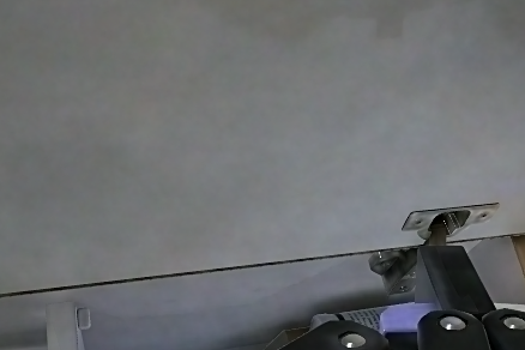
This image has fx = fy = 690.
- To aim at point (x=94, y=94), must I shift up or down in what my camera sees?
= up
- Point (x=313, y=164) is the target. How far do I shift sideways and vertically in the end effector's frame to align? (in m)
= 0.030 left, 0.024 down
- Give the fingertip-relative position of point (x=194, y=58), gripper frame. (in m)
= 0.077 left, 0.038 up, 0.121 forward
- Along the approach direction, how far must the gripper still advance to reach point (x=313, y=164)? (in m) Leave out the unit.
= 0.182
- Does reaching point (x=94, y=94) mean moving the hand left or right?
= left
